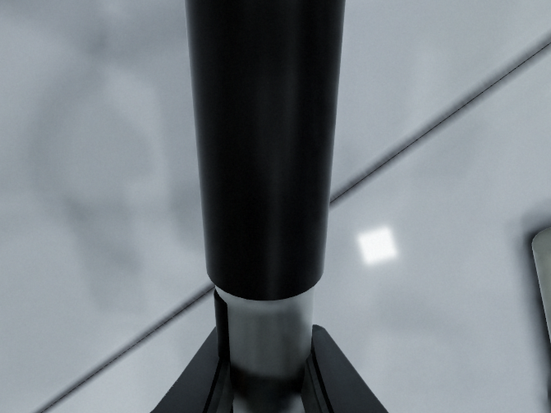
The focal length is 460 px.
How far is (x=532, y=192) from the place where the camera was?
0.530ft

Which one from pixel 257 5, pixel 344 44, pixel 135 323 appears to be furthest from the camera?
pixel 135 323

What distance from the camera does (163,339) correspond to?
0.191 meters

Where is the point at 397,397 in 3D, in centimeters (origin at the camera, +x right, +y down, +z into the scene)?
(5.5, 8.7, 20.9)

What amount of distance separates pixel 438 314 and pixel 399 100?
9.0 cm

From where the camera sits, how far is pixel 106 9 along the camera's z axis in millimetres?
133

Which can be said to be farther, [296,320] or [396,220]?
[396,220]

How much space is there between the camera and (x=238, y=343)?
0.248 feet

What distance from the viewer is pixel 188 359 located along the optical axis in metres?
0.196

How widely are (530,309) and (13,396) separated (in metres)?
0.228

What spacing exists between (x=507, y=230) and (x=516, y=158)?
0.028 m

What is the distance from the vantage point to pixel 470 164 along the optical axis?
15.6cm

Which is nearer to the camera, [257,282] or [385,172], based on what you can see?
[257,282]

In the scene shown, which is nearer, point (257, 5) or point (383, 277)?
point (257, 5)

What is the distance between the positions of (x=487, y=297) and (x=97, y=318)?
0.156m

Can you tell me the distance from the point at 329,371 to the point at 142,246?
11.0 centimetres

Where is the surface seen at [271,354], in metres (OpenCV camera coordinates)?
(-0.001, 0.024, 0.075)

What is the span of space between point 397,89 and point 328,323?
0.095 meters

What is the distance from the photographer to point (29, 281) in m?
0.176

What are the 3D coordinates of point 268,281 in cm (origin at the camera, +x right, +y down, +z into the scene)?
(-0.1, 1.1, 6.6)

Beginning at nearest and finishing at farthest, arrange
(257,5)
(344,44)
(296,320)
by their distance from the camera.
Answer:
(257,5)
(296,320)
(344,44)

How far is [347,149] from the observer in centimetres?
15.3

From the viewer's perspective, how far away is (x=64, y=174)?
0.156 metres
